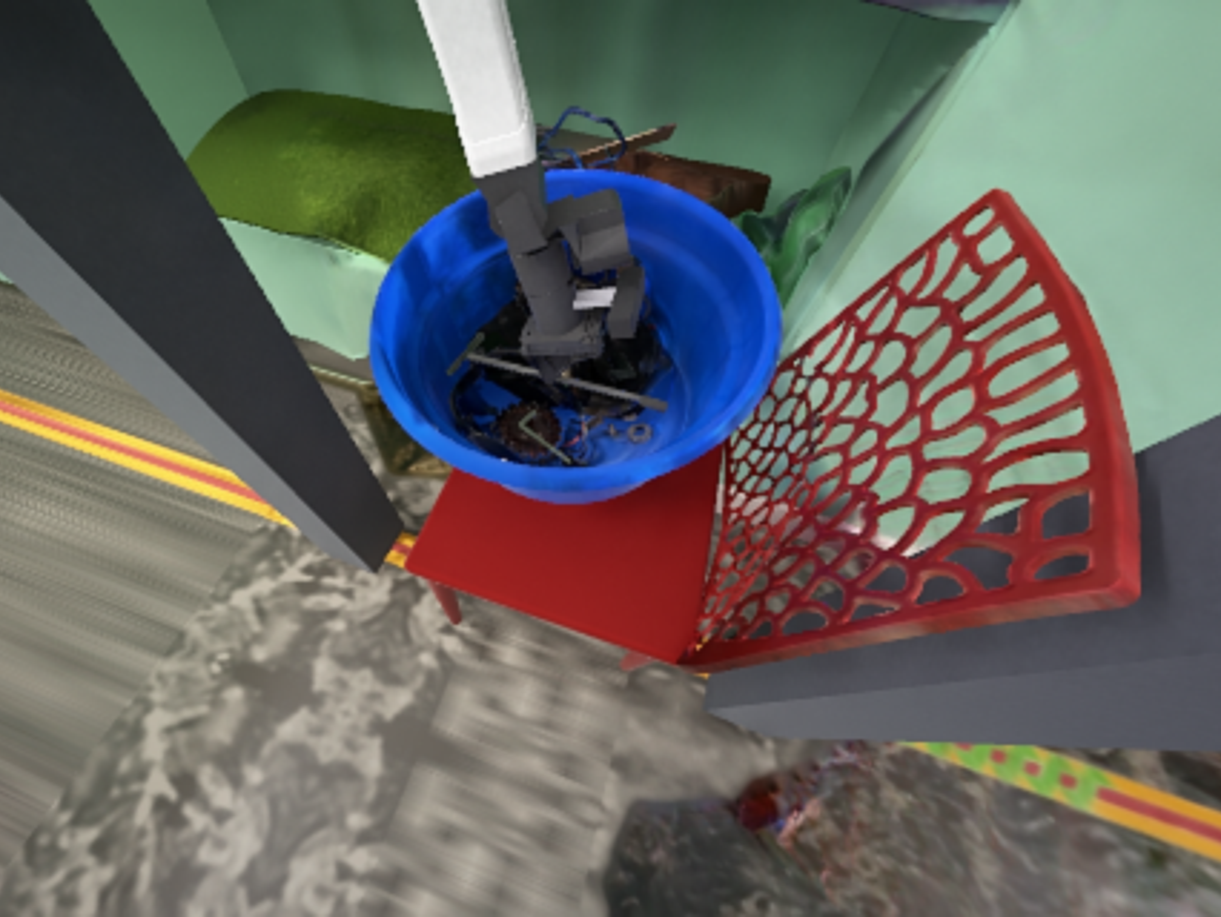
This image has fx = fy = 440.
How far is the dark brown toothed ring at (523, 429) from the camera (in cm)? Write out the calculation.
True size ≈ 10.6 cm
Opposite edges: (496, 429), (561, 429)
Size in pixels = 561 − 496 = 65 px
Depth = focal length × true size ÷ size in pixels = 440 × 10.6 ÷ 65 = 71.8 cm
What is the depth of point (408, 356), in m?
0.575
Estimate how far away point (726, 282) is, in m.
0.596
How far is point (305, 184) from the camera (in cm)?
87.5
